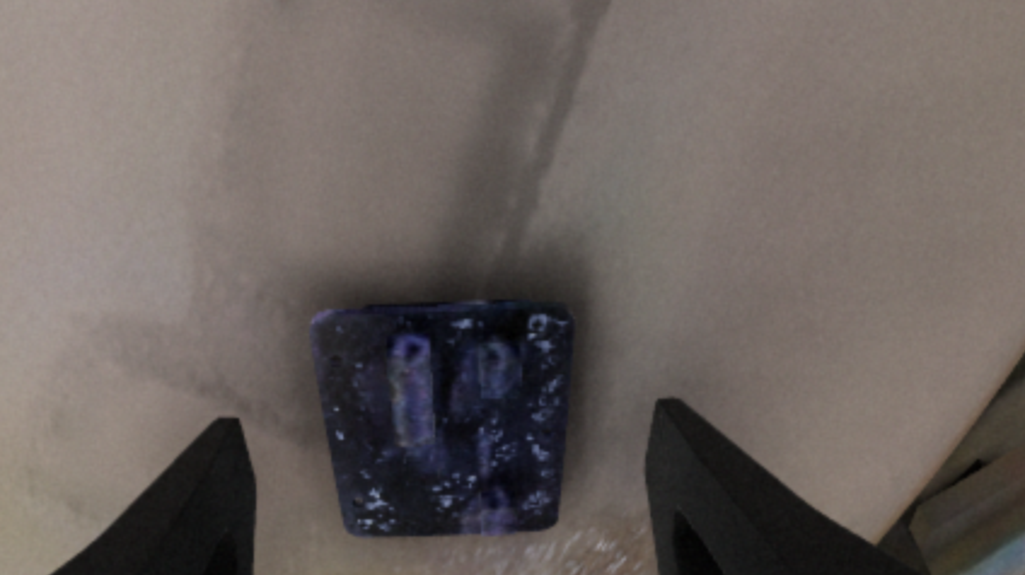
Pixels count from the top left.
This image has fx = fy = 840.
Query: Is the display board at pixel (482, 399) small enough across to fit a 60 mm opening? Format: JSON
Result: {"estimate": true}
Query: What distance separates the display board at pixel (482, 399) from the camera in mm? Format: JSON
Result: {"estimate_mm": 110}
